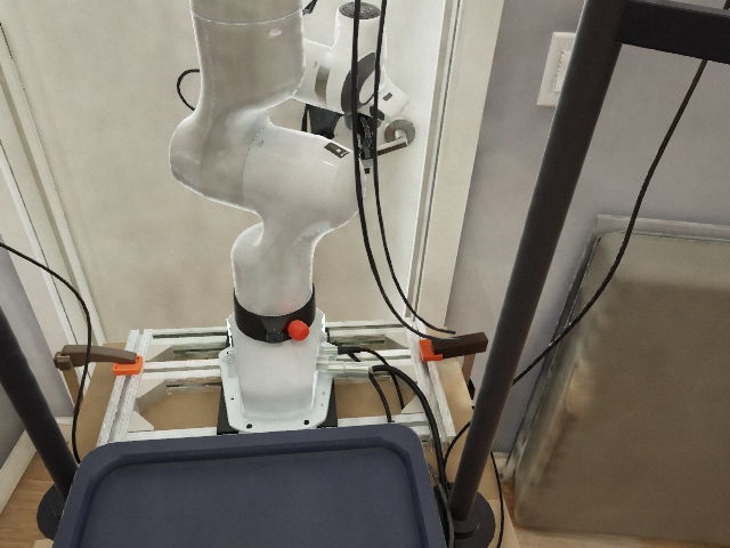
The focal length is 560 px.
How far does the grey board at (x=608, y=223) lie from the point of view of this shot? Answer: Approximately 1.07 m.
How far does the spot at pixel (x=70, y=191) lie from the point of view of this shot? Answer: Approximately 1.23 m.
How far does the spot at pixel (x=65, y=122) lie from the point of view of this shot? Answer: Approximately 1.14 m.
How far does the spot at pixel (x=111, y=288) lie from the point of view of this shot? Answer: Approximately 1.41 m.
